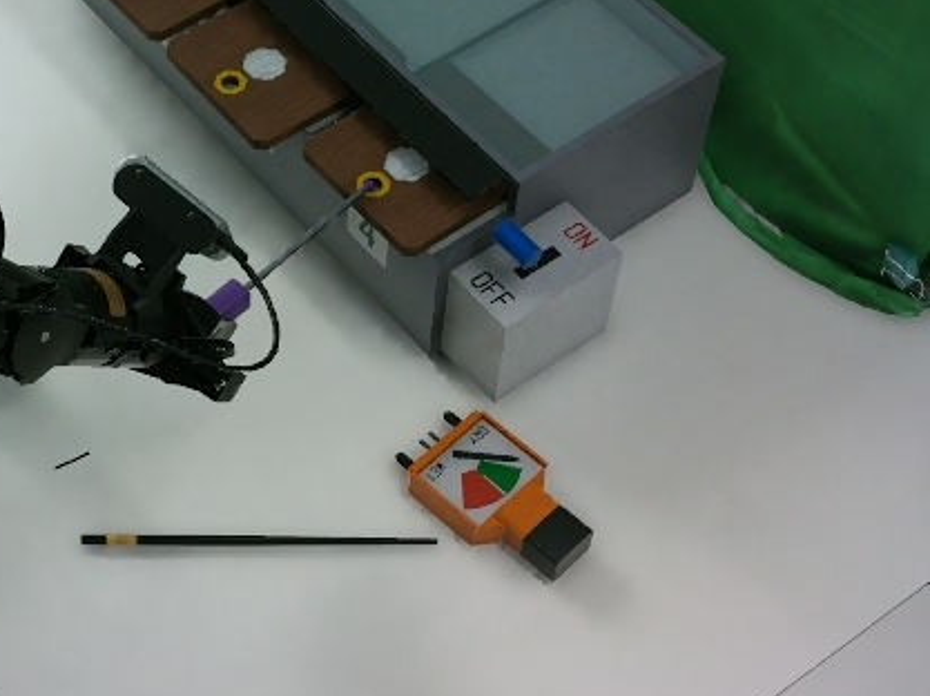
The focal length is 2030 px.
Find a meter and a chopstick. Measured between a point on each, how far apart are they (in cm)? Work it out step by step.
Meter: at (516, 505), depth ≈ 133.0 cm
Chopstick: at (270, 538), depth ≈ 134.1 cm
Difference across the image ≈ 16.2 cm
Depth difference = 134.1 − 133.0 = 1.1 cm
Total distance = √(difference across the image² + depth difference²) = √(16.2² + 1.1²) = 16.2 cm
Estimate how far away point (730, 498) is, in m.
1.36
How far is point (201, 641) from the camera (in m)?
1.30
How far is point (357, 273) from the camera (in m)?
1.47
